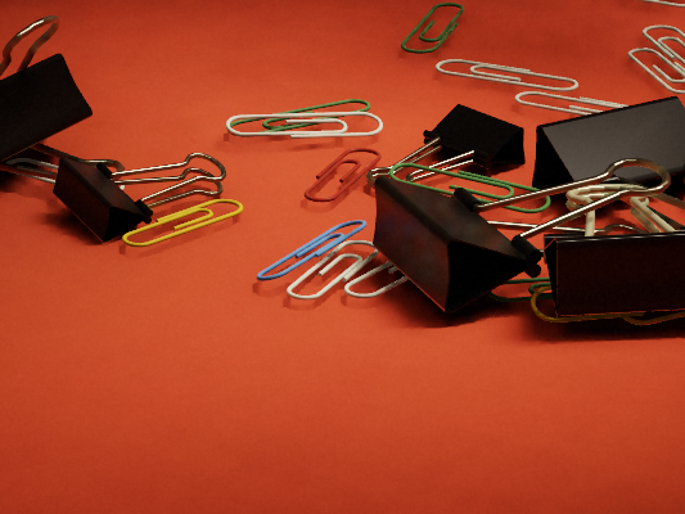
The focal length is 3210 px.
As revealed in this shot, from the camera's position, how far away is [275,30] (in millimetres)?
696

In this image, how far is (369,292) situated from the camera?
1.874 feet

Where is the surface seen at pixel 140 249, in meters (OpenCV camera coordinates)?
(-0.037, -0.001, 0.589)

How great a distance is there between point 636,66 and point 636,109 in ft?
0.203

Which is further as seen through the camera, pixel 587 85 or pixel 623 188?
pixel 587 85

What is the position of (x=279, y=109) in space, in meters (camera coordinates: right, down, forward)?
(-0.013, -0.030, 0.653)

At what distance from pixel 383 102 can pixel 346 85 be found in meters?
0.012

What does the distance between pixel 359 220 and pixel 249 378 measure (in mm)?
59

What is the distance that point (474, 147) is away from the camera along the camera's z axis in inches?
24.48

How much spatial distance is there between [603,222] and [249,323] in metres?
0.078

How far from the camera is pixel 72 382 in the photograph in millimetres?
539

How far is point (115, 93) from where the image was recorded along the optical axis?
66.2cm

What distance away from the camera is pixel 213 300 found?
1.866 ft

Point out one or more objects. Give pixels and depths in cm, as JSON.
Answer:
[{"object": "green paper clip", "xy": [459, 175], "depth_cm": 60.8}, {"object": "red paper clip", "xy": [359, 175], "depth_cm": 61.5}, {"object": "small black binder clip", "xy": [120, 215], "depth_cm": 59.7}]

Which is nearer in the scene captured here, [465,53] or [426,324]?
[426,324]

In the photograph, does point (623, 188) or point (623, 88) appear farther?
point (623, 88)

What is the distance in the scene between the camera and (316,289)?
0.573 m

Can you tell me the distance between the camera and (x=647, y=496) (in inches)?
19.68
